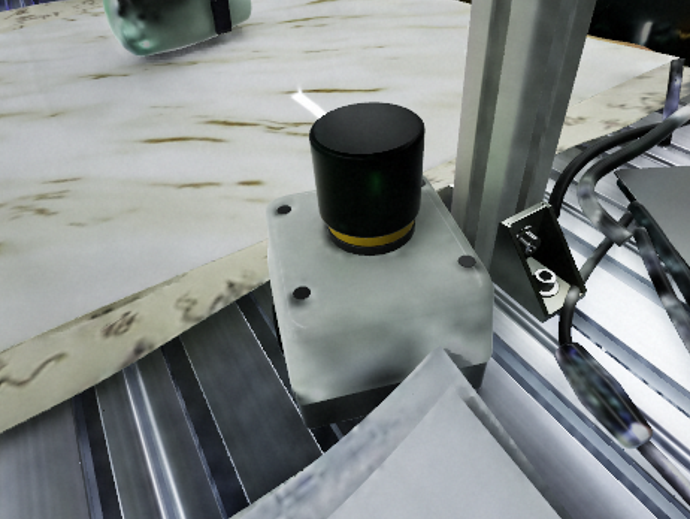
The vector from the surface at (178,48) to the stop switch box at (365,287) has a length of 0.459 m.
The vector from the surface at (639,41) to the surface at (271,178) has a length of 1.182 m.
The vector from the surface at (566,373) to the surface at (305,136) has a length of 0.239 m.
